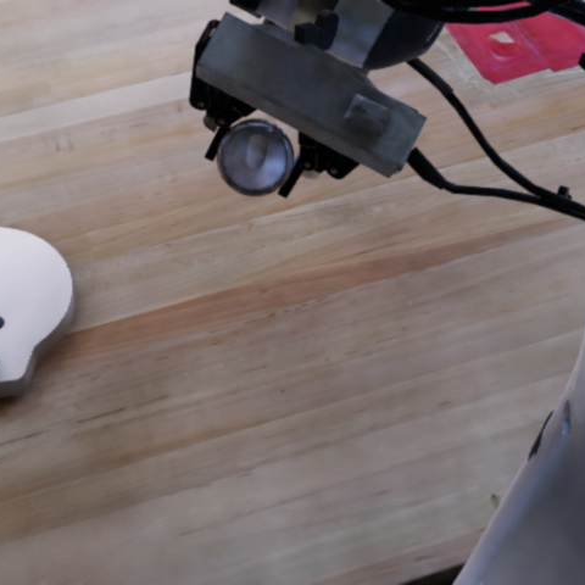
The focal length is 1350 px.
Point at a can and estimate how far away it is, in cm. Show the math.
Position in the image: (251, 159)
Endpoints: (255, 118), (255, 196)
Size in the image = 196 - 118 = 78 px
Real size ≈ 5.2 cm
Distance from the camera = focal length × real size / size in the image = 1350 × 5.2 / 78 = 90.0 cm
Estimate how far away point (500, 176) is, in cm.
118.9
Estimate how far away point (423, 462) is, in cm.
100.1
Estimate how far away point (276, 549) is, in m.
0.957
